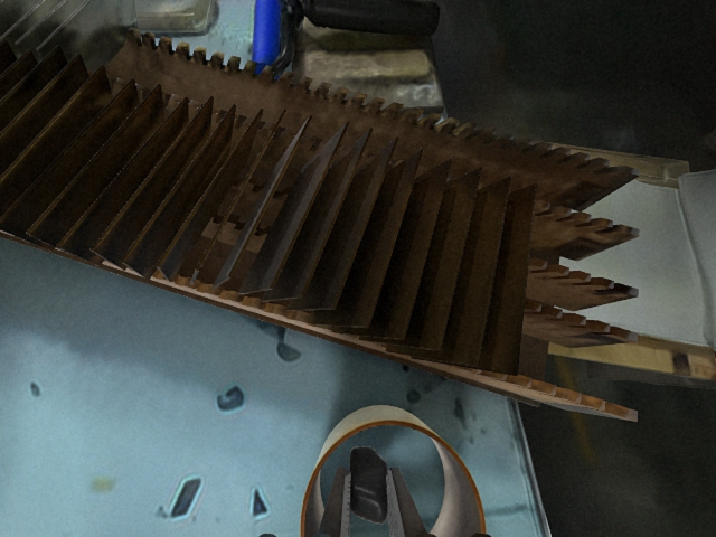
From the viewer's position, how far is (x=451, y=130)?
0.215 m

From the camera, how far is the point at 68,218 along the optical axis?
0.444 ft

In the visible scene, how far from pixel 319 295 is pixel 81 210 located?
0.407 feet

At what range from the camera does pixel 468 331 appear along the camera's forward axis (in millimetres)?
116

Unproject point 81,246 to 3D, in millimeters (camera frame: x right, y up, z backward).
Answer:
(-125, 10, -132)

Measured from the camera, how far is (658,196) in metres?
0.430

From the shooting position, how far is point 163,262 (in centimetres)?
11.8

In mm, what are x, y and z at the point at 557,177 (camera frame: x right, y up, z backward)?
(155, 71, -227)

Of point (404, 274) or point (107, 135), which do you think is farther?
point (107, 135)

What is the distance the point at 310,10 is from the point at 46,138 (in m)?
0.256

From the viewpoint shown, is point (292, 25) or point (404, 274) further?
point (292, 25)

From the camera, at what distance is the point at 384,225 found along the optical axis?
135 millimetres

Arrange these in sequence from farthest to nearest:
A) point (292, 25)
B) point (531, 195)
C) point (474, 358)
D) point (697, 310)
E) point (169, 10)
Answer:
point (697, 310) > point (169, 10) > point (292, 25) > point (531, 195) > point (474, 358)

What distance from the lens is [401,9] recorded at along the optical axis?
283 millimetres

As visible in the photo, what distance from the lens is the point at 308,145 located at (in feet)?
0.671

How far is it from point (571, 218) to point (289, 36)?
29.0 centimetres

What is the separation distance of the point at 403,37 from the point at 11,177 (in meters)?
0.341

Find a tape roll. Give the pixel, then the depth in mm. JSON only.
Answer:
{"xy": [462, 487], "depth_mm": 160}
